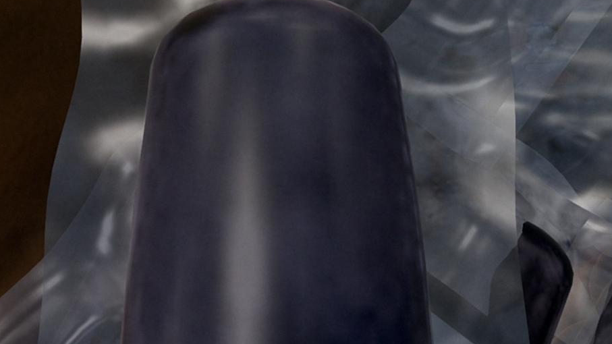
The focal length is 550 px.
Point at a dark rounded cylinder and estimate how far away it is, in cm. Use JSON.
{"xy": [223, 99], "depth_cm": 7.4}
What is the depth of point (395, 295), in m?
0.072
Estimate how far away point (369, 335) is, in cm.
6.8
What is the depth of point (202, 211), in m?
0.071
